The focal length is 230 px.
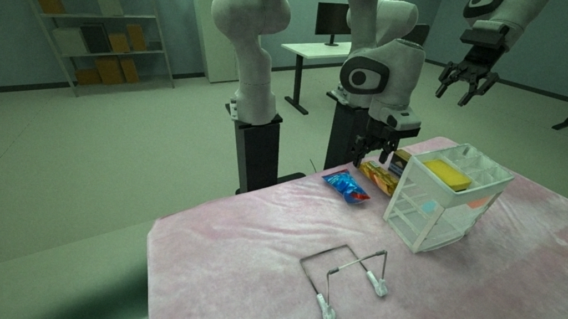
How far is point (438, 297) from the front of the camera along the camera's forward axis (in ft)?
1.791

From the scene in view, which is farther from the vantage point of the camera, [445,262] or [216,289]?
[445,262]

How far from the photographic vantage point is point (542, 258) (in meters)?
0.646

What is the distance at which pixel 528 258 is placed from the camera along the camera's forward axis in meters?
0.642

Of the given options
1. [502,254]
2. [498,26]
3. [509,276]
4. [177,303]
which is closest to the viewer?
[177,303]

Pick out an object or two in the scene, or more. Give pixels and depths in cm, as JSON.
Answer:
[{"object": "blue snack bag", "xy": [353, 188], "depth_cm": 74.3}, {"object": "metal wire stand", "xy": [328, 311], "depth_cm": 47.7}, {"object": "gold biscuit packet", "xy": [389, 184], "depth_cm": 80.0}]

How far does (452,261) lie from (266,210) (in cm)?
54.0

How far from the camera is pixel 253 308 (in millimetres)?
506

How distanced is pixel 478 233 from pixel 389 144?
0.392 metres

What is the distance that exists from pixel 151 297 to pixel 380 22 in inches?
42.43

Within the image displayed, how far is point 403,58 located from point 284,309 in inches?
23.88

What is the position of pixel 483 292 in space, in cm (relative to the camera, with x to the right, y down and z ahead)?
(48.9, 32.7, 56.0)

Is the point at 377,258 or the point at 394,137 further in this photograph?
the point at 377,258

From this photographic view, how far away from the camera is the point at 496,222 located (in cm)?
74.4

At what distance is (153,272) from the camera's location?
1.831 feet

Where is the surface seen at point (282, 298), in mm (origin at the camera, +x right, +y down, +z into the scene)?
(-3, 320, 525)

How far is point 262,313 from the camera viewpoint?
1.638 feet

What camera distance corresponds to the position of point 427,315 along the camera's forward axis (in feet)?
1.682
